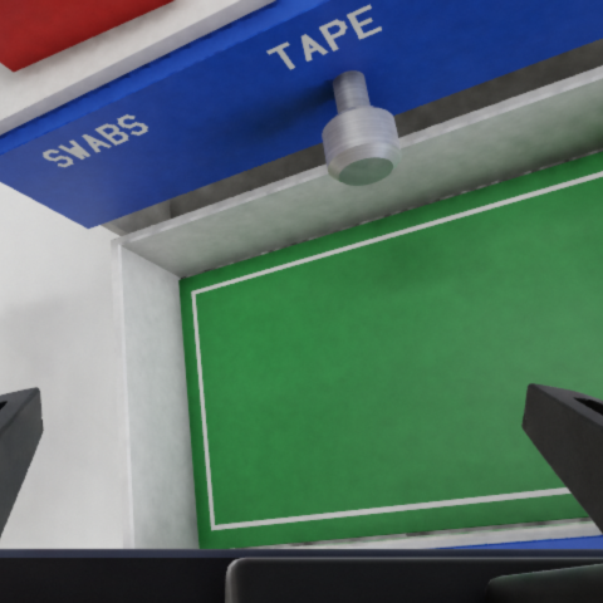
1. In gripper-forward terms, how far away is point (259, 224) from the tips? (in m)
Approx. 0.170 metres.
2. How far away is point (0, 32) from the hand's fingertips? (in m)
Around 0.156 metres to point (0, 32).
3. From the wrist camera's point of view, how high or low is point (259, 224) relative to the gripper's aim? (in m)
Looks like 0.010 metres up.
